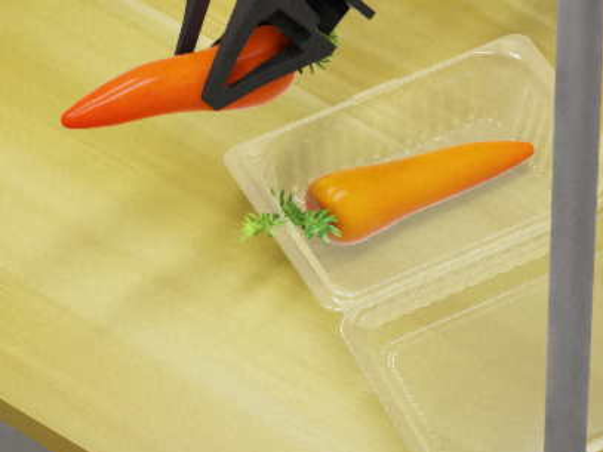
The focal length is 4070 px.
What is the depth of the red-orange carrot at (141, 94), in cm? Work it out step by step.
Actual span ≈ 3.0 cm
Edge pixels: (137, 66), (145, 118)
Span in the image = √((145 − 137)² + (118 − 66)²) = 53 px
Depth = focal length × actual span ÷ span in the image = 4070 × 3.0 ÷ 53 = 230.4 cm
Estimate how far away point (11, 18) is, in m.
2.558
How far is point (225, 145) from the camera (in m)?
2.496
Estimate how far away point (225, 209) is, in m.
2.465
